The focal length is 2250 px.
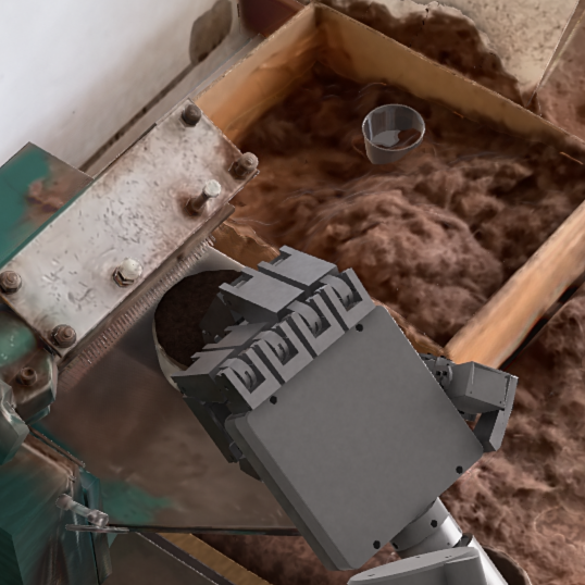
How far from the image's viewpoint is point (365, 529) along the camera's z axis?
4.564 feet

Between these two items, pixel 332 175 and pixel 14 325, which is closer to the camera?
pixel 14 325

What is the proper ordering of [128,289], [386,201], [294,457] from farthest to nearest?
[386,201], [128,289], [294,457]

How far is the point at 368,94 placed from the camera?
2019 millimetres

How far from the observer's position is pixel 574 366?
1.86 metres

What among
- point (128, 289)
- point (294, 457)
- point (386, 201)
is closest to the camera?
point (294, 457)

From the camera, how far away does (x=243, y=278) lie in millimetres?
1456

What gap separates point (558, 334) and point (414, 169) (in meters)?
0.19

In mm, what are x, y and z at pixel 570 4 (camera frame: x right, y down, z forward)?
(244, -253, 1985)

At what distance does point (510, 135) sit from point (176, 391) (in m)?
0.52

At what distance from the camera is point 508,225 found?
1882 mm

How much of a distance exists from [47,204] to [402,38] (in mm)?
499

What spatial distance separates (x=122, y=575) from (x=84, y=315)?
32.4 centimetres

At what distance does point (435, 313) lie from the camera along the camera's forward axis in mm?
1813

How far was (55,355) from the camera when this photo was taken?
1.47 meters

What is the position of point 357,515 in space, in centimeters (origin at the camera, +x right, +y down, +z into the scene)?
(4.0, 13.8, 139.0)

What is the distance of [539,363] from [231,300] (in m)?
0.50

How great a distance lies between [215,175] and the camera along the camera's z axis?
1.53 metres

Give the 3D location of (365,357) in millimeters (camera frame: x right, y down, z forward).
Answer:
(46, 41, 1409)

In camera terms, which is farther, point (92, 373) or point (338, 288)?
point (92, 373)

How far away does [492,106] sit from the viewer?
6.384ft

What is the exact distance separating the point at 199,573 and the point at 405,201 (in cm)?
37.5

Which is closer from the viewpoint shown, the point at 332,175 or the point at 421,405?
the point at 421,405
